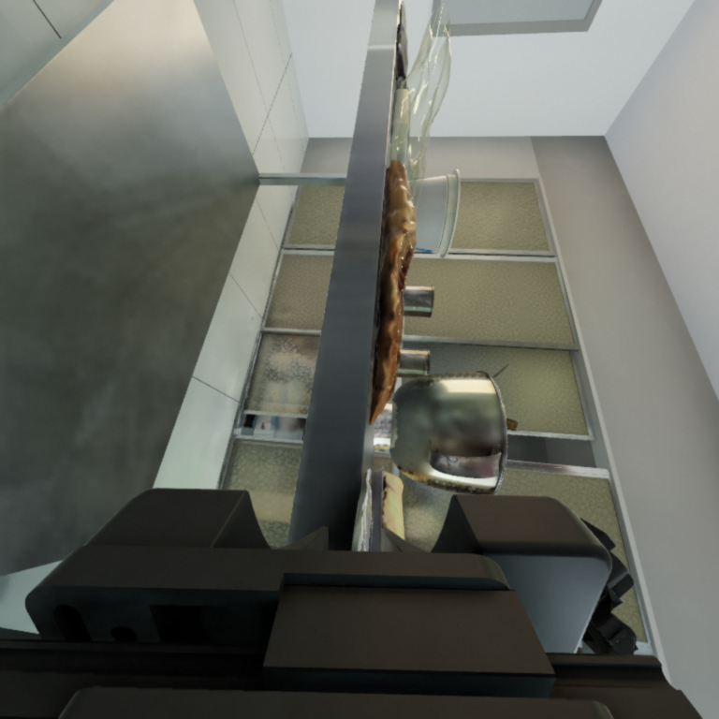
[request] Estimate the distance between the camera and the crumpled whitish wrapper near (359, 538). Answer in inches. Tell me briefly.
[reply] Estimated at 5.0 inches.
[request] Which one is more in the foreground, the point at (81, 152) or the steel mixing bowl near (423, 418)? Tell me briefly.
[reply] Going with the steel mixing bowl near (423, 418).
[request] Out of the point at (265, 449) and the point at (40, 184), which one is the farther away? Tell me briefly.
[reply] The point at (265, 449) sits farther back.
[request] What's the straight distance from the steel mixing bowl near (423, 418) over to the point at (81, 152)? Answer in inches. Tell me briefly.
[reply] About 33.6 inches, straight-line.
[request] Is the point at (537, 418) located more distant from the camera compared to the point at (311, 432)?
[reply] Yes
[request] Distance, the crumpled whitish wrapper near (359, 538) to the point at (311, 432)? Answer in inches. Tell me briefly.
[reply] That's roughly 2.7 inches.
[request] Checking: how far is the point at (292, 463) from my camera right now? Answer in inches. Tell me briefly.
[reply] 60.5 inches from the camera.
